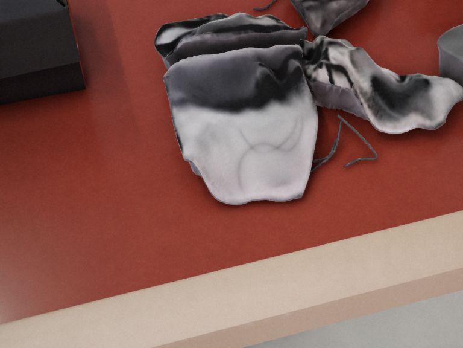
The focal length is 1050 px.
Input: Planning a pinch grasp: is the grey drawstring pouch located at <240, 151> narrower than the 0.076m finger gap? Write 1 for yes and 0 for no.
Output: 0
